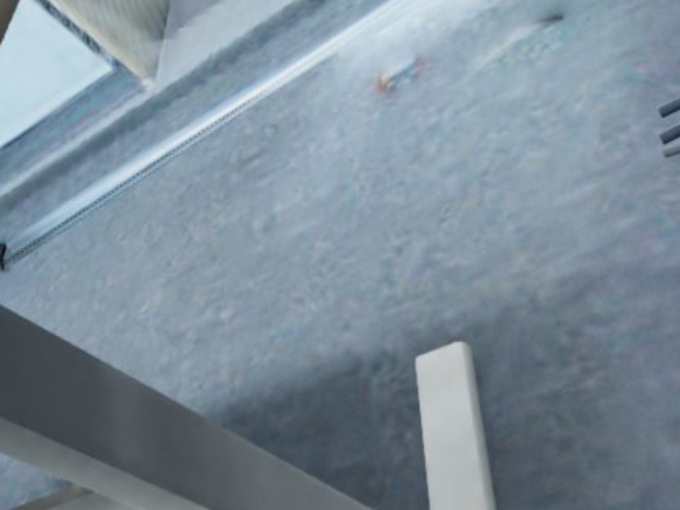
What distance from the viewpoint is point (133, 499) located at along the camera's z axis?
40.4cm

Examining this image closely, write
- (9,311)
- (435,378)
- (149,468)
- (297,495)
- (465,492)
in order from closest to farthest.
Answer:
(9,311) < (149,468) < (297,495) < (465,492) < (435,378)

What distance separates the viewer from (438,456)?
76.1 cm

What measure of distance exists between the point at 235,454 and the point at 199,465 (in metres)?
0.03

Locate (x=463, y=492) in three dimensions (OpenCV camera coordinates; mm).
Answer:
(117, 224, 724)

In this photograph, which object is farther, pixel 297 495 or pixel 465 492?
pixel 465 492

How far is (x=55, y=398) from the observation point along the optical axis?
0.36 m

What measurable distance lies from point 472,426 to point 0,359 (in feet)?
1.69

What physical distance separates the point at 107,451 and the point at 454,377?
0.48 meters

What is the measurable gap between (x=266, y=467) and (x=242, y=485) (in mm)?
28

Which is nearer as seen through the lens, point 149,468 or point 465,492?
point 149,468

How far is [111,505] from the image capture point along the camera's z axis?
0.49 m

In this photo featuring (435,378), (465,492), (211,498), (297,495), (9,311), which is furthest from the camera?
(435,378)

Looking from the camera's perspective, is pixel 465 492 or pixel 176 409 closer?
pixel 176 409

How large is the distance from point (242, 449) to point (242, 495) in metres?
0.03

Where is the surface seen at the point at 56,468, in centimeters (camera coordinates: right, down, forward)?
(-13.8, 10.4, 37.3)

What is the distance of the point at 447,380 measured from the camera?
0.80m

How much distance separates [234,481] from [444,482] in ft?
1.14

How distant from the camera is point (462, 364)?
0.80 metres

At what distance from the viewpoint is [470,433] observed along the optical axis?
2.473 ft

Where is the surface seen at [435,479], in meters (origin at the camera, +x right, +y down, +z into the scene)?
(0.094, 0.219, 0.749)

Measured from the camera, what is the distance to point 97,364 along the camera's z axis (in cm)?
39.4

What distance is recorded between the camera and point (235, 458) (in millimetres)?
455
